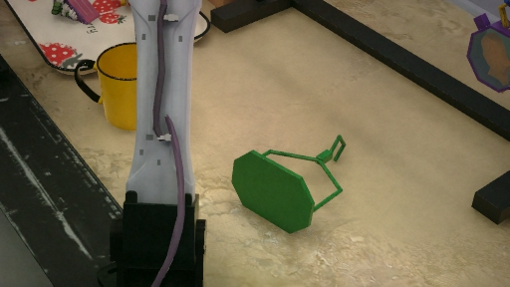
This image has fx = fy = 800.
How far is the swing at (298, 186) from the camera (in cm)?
97.1
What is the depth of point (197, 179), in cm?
100.5
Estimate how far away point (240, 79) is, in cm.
117.7
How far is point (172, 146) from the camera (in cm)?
70.0
